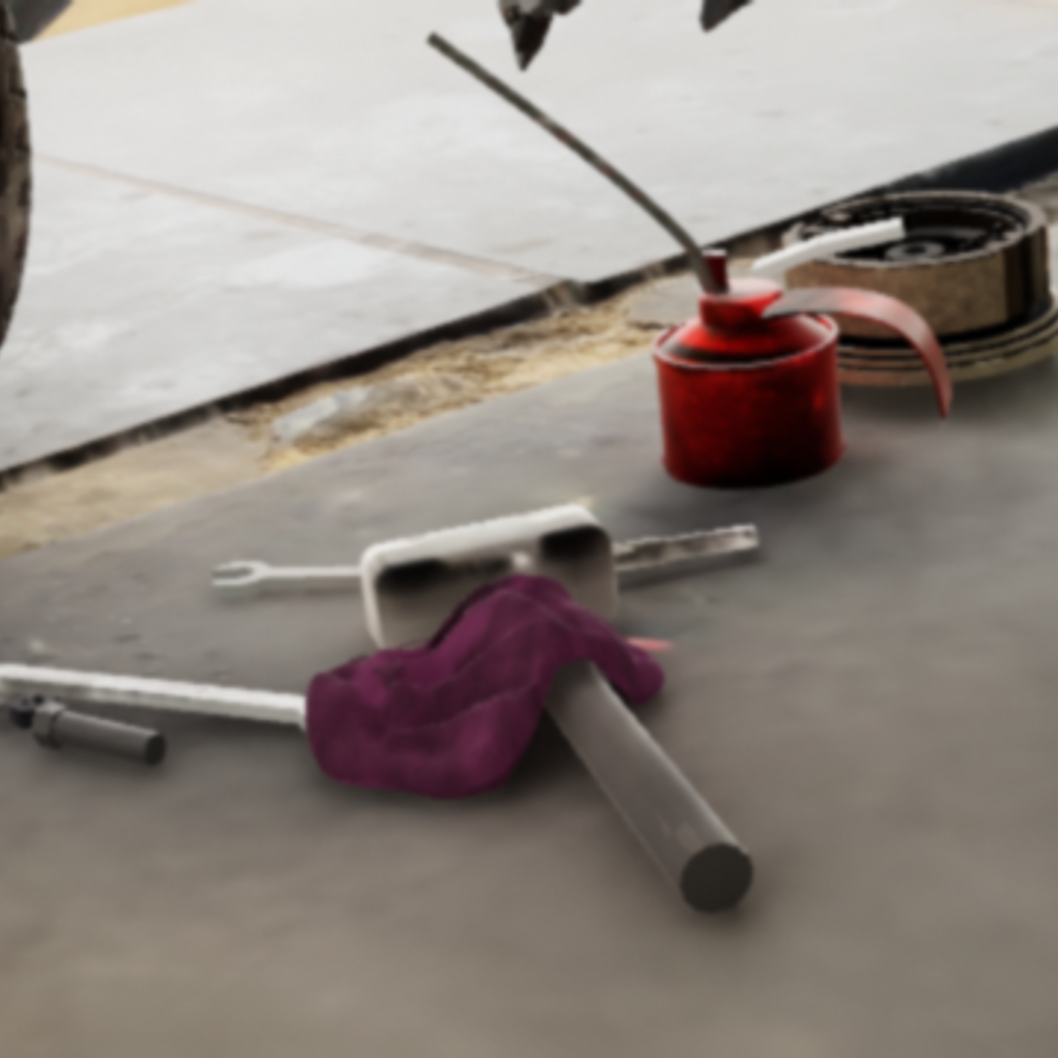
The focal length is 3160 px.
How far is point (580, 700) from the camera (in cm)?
115.6
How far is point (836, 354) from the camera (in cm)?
143.8
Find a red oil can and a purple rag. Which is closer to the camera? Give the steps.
Red oil can: at (745, 392), depth ≈ 140.7 cm
Purple rag: at (462, 718), depth ≈ 116.4 cm
Compare the depths: 116.4 < 140.7
Closer to the camera: purple rag
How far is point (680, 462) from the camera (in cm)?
143.7
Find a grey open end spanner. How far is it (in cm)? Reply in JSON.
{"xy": [342, 577], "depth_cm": 136.1}
